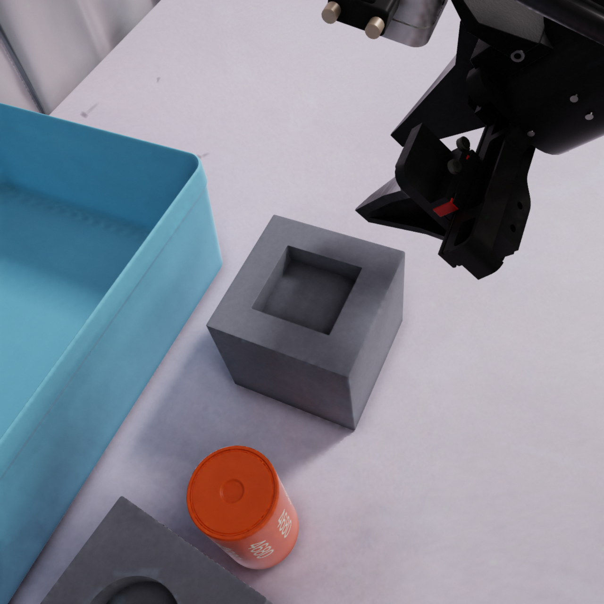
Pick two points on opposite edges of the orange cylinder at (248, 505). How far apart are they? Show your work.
Real span ~ 4.6 cm
Opposite edges: (200, 530), (284, 487)
Apparent span = sqrt((284 - 200)**2 + (530 - 487)**2) = 94 px
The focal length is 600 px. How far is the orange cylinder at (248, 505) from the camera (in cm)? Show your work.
Distance from the camera = focal length * real span / apparent span = 600 * 4.6 / 94 = 29.4 cm
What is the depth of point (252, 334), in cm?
34.5
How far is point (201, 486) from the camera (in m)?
0.30
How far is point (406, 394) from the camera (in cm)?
39.9
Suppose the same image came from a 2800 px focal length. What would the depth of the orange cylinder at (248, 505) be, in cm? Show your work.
Distance from the camera = focal length * real span / apparent span = 2800 * 4.6 / 94 = 137.0 cm
